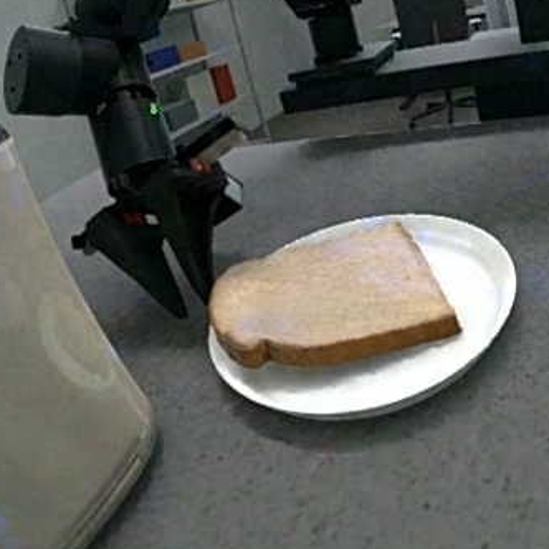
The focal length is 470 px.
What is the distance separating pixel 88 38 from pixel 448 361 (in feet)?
1.020

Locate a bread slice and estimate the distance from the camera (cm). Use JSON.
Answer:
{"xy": [392, 293], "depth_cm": 26.2}

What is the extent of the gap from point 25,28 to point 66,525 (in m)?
0.282

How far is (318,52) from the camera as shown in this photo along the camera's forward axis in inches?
21.26

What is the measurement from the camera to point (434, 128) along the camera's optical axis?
555 mm

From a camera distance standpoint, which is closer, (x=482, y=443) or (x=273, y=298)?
(x=482, y=443)

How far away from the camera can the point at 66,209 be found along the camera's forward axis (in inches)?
30.07

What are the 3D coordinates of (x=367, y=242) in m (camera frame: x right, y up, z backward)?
(0.062, 0.021, -0.309)

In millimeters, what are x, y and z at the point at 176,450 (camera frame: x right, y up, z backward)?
(-57, -97, -245)

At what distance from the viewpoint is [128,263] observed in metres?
0.310

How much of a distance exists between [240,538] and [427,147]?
1.480 feet

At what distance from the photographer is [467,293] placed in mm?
267

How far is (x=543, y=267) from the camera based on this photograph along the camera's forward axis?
26.1 cm

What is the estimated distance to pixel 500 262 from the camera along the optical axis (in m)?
0.259

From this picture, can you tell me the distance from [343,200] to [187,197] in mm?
186

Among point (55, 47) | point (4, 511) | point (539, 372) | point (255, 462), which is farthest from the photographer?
point (55, 47)

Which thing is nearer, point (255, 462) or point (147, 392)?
point (255, 462)

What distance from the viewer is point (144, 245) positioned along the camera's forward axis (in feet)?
1.074
